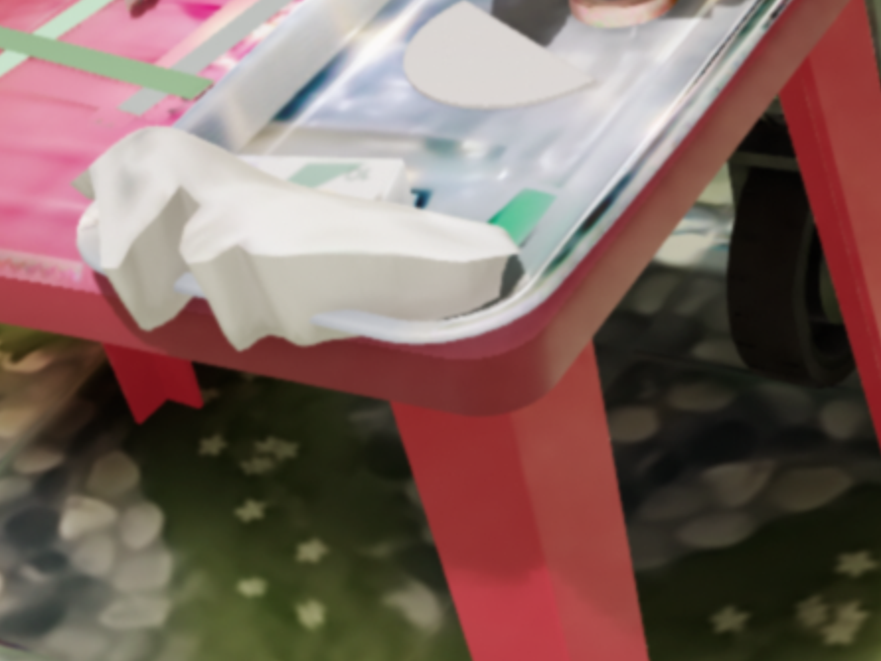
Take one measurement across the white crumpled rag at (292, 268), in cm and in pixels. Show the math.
Real size: about 13.0 cm
Edge pixels: (98, 210), (449, 316)
Size in pixels = sqrt((449 - 98)^2 + (316 - 210)^2) = 367 px
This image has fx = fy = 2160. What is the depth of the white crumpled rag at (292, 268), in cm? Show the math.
Distance from the camera = focal length * real size / size in pixels = 2160 * 13.0 / 367 = 76.5 cm
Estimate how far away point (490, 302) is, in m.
0.753
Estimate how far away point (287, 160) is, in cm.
82.3
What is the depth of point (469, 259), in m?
0.728
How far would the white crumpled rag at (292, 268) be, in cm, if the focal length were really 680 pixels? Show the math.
Distance from the camera = focal length * real size / size in pixels = 680 * 13.0 / 367 = 24.1 cm
